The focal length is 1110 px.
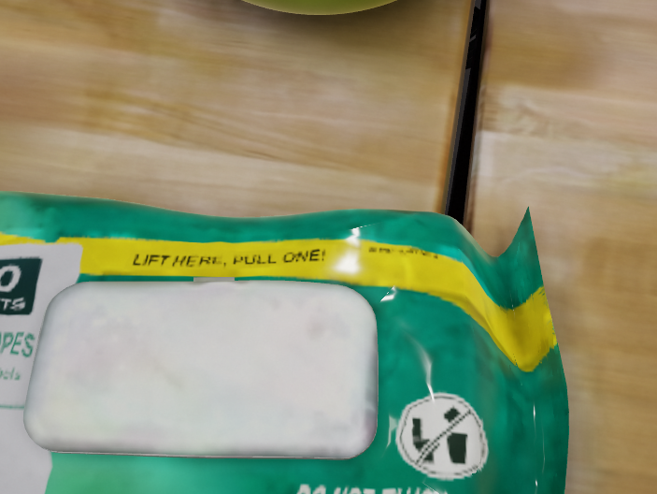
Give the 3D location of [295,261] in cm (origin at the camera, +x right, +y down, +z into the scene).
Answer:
(-1.2, 0.5, 39.3)

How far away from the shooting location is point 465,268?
1.323ft

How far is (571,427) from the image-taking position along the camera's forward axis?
1.349 ft

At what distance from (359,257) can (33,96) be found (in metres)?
0.195

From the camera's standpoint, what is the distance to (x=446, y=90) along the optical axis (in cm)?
51.3

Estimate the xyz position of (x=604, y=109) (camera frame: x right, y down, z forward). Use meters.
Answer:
(0.126, -0.062, 0.507)

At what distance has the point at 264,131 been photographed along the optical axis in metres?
0.495

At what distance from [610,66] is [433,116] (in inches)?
3.60

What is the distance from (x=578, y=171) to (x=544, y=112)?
3.6cm

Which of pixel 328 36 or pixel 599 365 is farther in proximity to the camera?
pixel 328 36

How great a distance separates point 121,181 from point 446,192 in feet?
0.457

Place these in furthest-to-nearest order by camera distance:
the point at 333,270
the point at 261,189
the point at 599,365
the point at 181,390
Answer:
the point at 261,189
the point at 599,365
the point at 333,270
the point at 181,390

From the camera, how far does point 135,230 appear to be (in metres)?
0.402

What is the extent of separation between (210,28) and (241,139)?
2.87 inches

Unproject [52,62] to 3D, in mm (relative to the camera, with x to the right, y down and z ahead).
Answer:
(-128, -86, 517)

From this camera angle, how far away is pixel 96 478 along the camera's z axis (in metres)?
0.353

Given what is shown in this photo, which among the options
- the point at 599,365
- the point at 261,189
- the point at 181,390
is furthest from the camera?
the point at 261,189

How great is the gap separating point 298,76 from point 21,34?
134 mm

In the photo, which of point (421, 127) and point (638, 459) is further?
point (421, 127)

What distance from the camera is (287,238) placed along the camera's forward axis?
0.400 metres

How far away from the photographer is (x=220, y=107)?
0.503 m

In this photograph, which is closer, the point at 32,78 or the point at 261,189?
the point at 261,189

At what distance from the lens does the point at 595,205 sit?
1.554 ft
